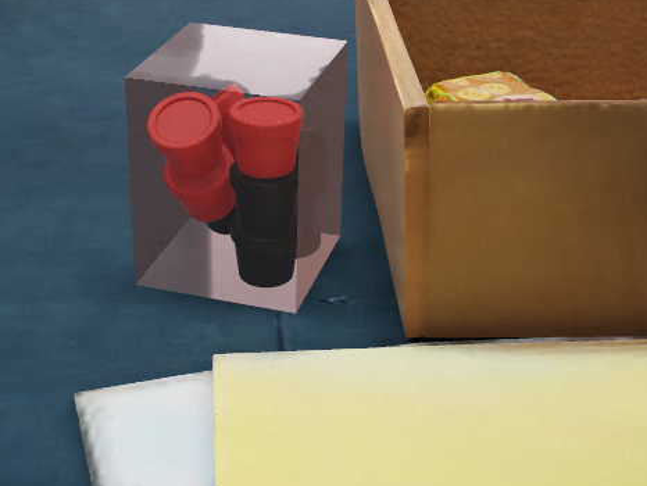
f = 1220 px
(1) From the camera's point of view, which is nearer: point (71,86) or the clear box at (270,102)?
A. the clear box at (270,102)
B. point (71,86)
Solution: A
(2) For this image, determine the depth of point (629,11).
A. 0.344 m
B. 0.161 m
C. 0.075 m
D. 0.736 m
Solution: D
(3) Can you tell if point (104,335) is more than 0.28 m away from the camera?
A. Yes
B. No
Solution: A
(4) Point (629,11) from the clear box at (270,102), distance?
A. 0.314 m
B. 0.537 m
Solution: A
